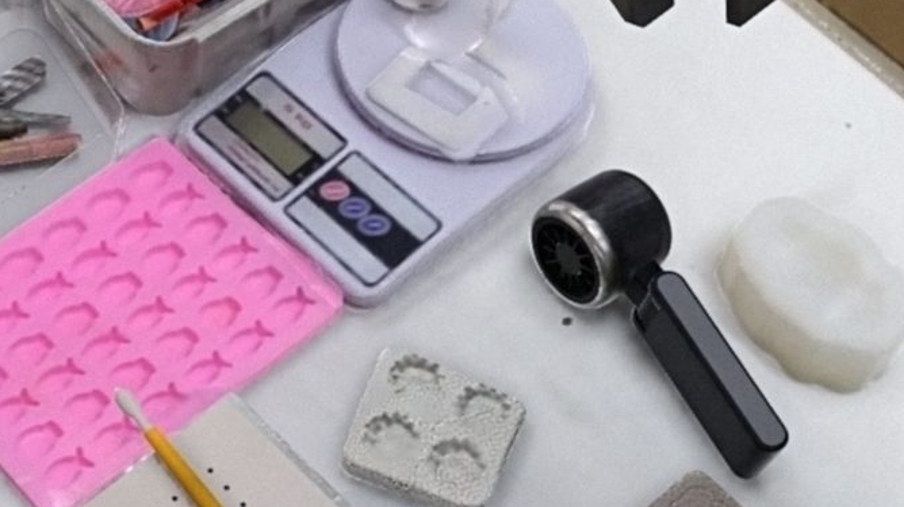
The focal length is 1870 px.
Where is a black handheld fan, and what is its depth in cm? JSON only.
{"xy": [589, 261], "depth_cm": 96.1}
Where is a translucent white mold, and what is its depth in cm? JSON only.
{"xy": [837, 335], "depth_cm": 95.4}
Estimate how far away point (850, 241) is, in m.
0.98
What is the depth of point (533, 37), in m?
1.04
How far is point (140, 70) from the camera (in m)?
0.99
